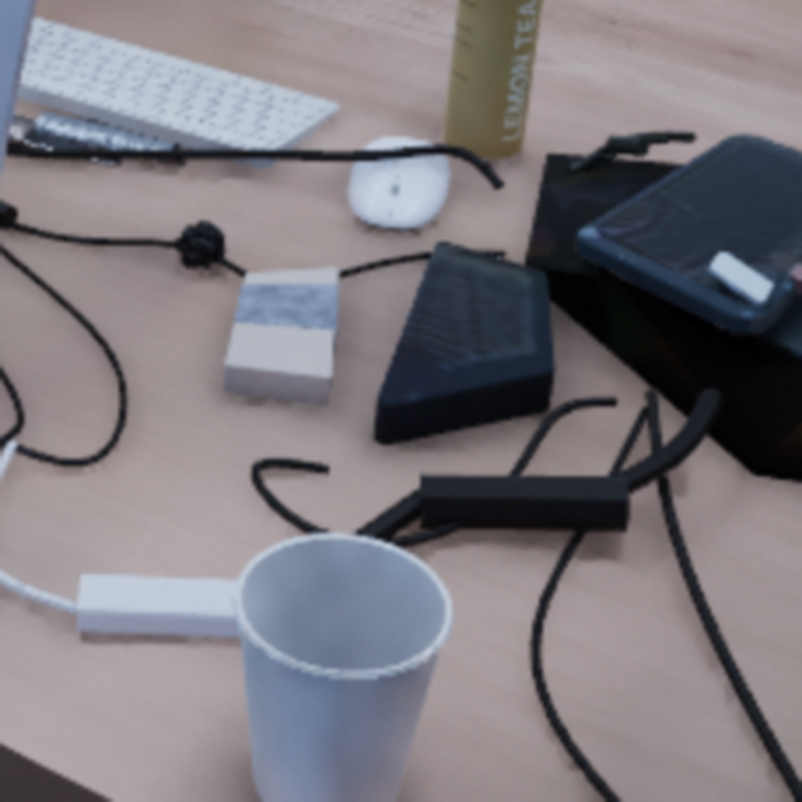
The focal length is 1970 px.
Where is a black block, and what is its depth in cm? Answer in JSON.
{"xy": [488, 358], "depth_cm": 102.3}
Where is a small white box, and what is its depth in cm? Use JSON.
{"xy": [288, 341], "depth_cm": 104.4}
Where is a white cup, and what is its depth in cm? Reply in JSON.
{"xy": [323, 691], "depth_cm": 71.7}
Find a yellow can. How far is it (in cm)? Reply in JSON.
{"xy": [506, 26], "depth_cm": 123.2}
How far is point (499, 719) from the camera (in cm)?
82.5
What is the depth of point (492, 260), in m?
1.115
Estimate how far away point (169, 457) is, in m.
0.979
